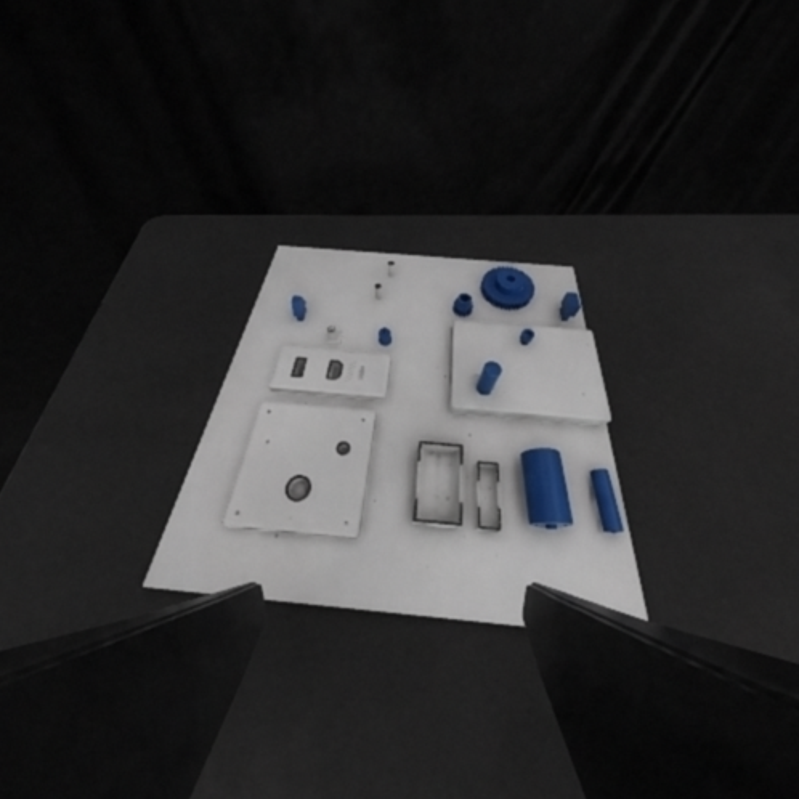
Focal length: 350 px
Determine the left-right offset of the large blue cylinder at (555,504) from the fingertips. Use centimeters. Just the number. Use signs: + is right.

11.8

The surface at (129,597) left of the gripper?

Yes

In the left-right direction, how far is the thin blue rod at (605,512) from the fingers in centimeters? Just the number. Positive means right.

16.6

